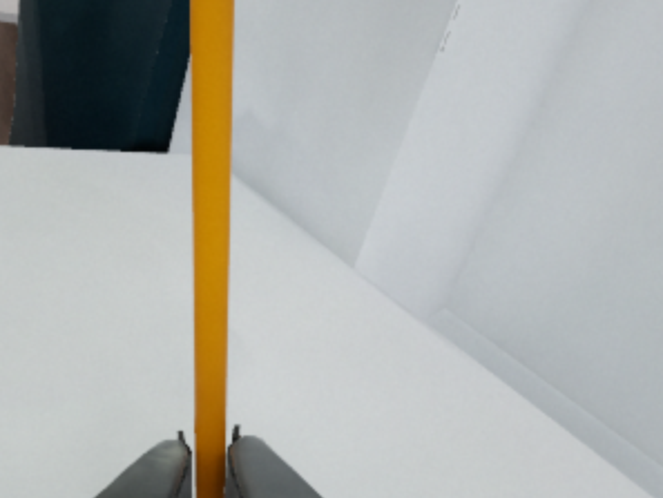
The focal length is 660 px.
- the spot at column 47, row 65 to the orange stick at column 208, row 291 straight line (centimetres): 116.2
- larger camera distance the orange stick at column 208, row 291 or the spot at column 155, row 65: spot at column 155, row 65
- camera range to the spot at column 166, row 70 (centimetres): 91.4
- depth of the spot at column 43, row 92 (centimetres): 110.5
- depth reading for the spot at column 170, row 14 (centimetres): 89.8
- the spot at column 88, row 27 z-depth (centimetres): 104.0
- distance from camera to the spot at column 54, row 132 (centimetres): 109.4
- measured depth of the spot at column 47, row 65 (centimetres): 108.9
